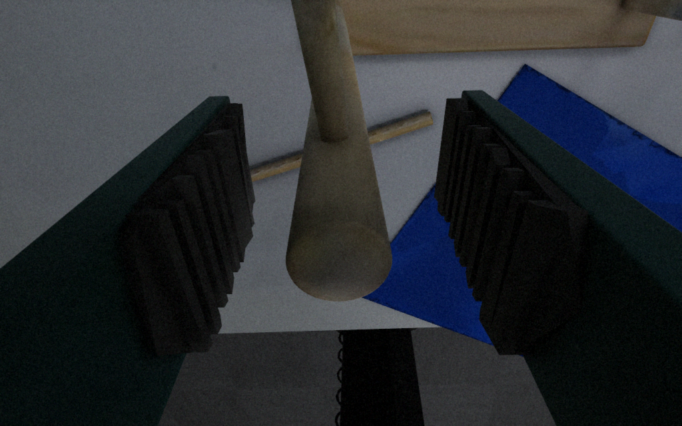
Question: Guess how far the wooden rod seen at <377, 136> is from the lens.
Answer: 430 millimeters

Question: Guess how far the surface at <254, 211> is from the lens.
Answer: 517 millimeters

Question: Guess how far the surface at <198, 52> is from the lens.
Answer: 399 millimeters

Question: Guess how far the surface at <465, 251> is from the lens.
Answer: 63 millimeters

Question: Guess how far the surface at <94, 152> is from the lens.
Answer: 473 millimeters

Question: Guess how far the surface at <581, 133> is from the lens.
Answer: 433 millimeters

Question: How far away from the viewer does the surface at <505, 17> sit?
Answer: 358 millimeters

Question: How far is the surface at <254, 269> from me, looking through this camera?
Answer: 582 millimeters

